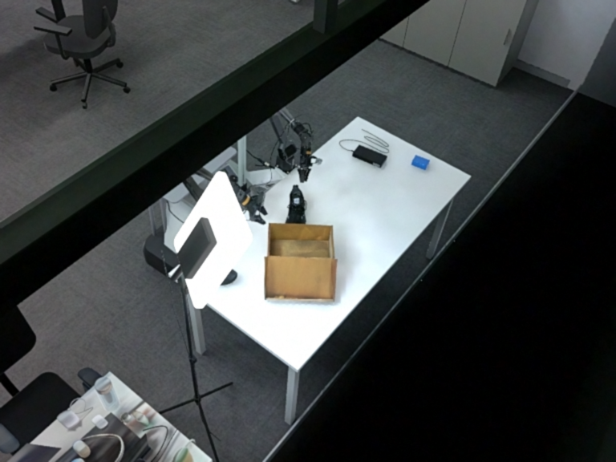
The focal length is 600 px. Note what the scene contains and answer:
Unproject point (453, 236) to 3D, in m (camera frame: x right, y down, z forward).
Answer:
(0.983, 0.035, 4.055)

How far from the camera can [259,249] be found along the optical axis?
3.033 m

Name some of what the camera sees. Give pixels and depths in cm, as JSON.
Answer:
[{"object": "black shoe", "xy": [297, 196], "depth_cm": 324.1}, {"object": "brown cardboard shoe box", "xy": [306, 264], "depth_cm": 285.7}, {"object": "laptop charger", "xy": [373, 157], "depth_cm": 347.9}]

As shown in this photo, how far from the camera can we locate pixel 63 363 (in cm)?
338.0

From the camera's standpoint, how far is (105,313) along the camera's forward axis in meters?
3.606

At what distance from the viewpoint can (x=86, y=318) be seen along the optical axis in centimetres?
357.3

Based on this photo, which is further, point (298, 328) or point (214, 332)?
point (214, 332)

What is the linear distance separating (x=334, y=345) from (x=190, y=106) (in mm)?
2655

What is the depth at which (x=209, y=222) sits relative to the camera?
6.569 feet

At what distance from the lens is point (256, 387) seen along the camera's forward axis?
3.358 m

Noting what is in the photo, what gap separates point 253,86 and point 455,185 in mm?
2464

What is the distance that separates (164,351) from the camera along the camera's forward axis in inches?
136.40

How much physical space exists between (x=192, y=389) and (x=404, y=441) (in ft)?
3.890

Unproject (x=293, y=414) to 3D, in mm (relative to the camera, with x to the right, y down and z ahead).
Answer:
(-74, 965, 3162)

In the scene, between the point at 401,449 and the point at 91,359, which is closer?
the point at 401,449

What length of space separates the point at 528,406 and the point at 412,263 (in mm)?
2139

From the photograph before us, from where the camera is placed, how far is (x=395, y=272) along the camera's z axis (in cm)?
393.0
